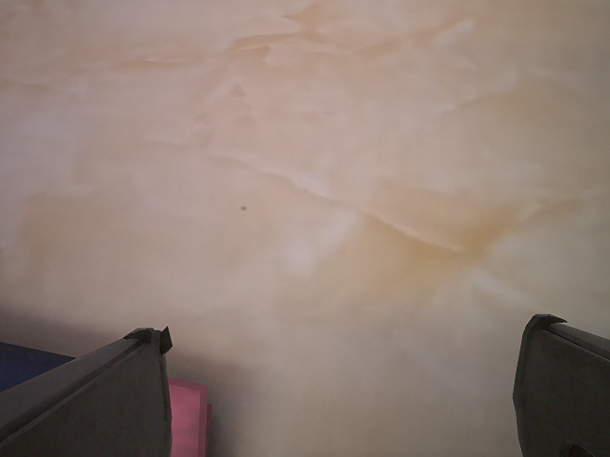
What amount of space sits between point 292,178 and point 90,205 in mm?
53

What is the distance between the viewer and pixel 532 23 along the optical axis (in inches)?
9.17

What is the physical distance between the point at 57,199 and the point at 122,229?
0.84 inches

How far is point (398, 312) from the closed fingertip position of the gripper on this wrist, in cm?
8.6

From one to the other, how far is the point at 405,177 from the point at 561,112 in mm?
53

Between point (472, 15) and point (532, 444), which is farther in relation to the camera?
point (472, 15)

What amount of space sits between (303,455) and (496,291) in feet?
0.194

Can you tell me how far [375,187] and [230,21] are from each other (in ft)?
0.281

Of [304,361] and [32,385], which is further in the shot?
[304,361]

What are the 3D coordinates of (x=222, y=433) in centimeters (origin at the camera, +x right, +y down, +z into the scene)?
(-1.7, 4.1, 14.4)

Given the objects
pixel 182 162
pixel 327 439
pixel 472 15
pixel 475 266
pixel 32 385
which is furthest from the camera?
pixel 472 15

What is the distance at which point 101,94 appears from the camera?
0.694ft

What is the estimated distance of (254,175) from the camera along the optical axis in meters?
0.190

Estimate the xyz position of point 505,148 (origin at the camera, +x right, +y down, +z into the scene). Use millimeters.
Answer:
(55, -22, 196)

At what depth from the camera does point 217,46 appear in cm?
22.6

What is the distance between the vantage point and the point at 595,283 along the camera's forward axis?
16.8 centimetres

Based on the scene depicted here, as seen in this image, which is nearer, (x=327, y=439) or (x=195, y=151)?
(x=327, y=439)

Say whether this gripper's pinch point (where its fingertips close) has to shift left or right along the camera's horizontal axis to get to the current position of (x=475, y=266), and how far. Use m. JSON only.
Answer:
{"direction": "right", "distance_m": 0.037}

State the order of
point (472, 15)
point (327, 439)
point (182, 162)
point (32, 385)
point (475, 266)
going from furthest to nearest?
1. point (472, 15)
2. point (182, 162)
3. point (475, 266)
4. point (327, 439)
5. point (32, 385)

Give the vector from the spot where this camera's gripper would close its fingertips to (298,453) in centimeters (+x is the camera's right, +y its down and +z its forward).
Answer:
(-0.5, 2.7, 6.3)

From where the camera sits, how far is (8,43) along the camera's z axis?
22.8 cm

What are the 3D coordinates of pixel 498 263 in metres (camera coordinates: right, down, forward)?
(0.046, 0.008, 0.171)

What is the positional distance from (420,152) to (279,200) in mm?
42

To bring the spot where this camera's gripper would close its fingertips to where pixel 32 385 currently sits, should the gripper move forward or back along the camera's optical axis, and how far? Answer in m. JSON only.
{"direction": "back", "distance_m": 0.025}

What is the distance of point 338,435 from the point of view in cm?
14.4

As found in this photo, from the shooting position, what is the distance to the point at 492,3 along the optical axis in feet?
0.788

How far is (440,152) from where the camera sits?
19.5cm
